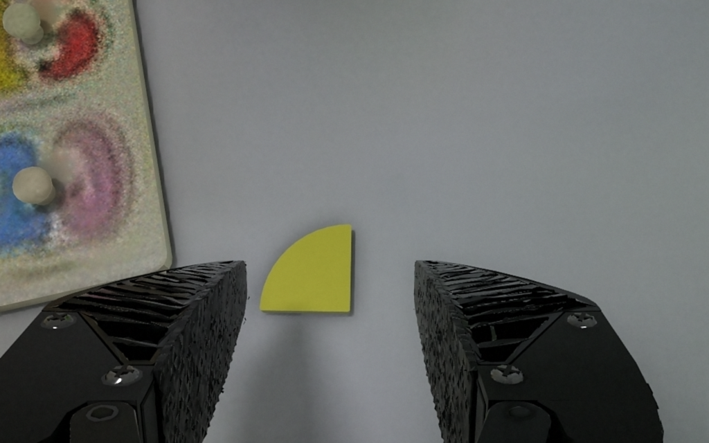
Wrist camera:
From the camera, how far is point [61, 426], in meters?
Point [61, 426] sits about 0.10 meters away.
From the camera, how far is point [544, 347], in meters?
Point [544, 347] sits about 0.12 meters away.
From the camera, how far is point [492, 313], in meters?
Point [492, 313] sits about 0.13 meters away.
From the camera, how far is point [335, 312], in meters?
Point [335, 312] sits about 0.23 meters away.
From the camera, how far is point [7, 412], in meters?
Point [7, 412] sits about 0.10 meters away.
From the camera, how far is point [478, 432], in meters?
Point [478, 432] sits about 0.11 meters away.
